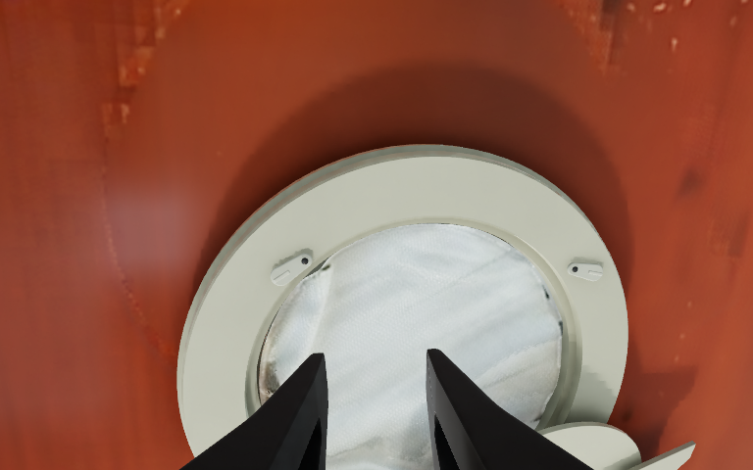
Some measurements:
State the up/down offset of the point at x=664, y=456 from the gripper's pointing line in the end effector's frame.
Answer: Down 15.9cm.
How far are the fingers' ends from the point at x=600, y=428?
Answer: 19.6cm.
How much approach distance remains between the fingertips and the point at x=664, y=456?
Answer: 10.6cm.
What depth does the camera see the point at x=267, y=310 at?
Answer: 20.7cm.
